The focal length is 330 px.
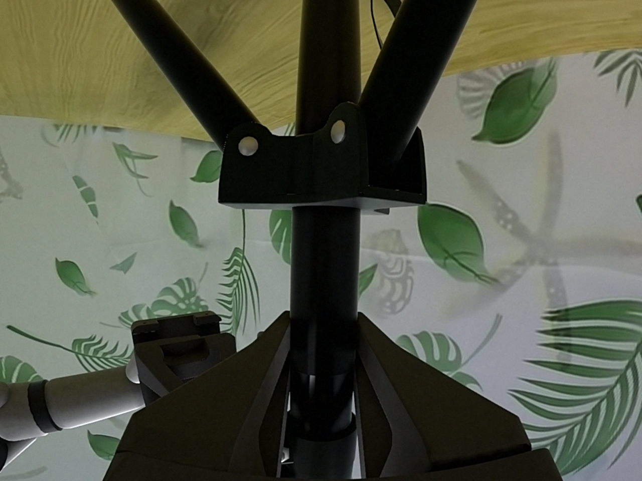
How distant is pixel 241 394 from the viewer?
0.054 m

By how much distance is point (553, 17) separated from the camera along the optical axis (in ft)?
0.578

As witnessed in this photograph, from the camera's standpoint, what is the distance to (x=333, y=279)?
0.313 ft

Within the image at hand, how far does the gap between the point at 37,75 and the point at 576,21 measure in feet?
1.872

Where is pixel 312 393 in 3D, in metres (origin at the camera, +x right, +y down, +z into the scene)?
(-0.003, 0.049, 0.096)

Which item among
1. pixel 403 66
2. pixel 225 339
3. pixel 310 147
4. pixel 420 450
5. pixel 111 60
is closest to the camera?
pixel 420 450

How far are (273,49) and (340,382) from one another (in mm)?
313

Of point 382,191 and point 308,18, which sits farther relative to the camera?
point 308,18

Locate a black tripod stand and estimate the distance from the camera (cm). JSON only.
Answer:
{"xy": [332, 166], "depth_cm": 8.2}

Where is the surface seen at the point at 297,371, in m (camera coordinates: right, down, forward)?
(-0.008, 0.042, 0.099)

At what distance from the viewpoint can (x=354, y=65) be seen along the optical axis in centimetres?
9.7

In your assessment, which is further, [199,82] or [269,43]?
[269,43]

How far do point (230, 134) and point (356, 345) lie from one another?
7.8 centimetres

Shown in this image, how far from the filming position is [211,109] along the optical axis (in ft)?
0.317

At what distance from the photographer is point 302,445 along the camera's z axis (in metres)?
0.095

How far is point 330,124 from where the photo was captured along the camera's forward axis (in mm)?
83

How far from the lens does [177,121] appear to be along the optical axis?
0.493 metres

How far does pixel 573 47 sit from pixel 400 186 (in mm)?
302
